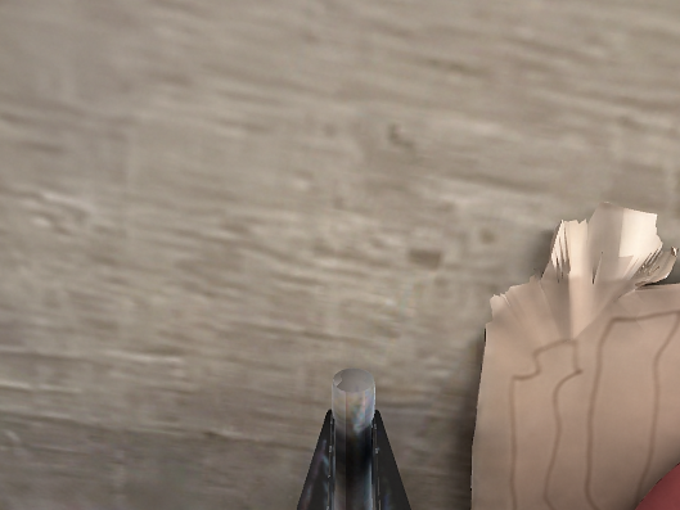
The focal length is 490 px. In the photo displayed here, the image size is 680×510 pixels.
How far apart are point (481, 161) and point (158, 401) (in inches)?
3.85

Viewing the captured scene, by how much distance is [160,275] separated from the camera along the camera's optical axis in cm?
11.3

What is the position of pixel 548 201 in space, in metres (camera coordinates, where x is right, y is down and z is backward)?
(0.045, -0.012, -0.104)

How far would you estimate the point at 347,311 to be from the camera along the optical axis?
115 millimetres

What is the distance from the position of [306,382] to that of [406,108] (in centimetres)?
7.0

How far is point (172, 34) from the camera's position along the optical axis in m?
0.09

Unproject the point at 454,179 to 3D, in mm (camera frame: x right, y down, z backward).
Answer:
(24, -16, -103)

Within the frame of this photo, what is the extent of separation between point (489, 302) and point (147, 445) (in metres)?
0.10

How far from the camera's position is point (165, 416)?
0.13 meters

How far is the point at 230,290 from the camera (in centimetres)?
11.4

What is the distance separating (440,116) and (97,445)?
0.395ft

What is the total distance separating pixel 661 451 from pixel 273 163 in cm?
11.9

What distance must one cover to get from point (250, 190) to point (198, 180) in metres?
0.01

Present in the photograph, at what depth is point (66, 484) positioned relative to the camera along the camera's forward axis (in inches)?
5.41

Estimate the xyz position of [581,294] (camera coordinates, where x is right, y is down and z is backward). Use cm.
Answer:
(5.5, 0.9, -10.9)

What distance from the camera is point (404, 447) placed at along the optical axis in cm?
13.0

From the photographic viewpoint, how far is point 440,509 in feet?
0.45

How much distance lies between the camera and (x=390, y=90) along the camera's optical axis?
0.317ft
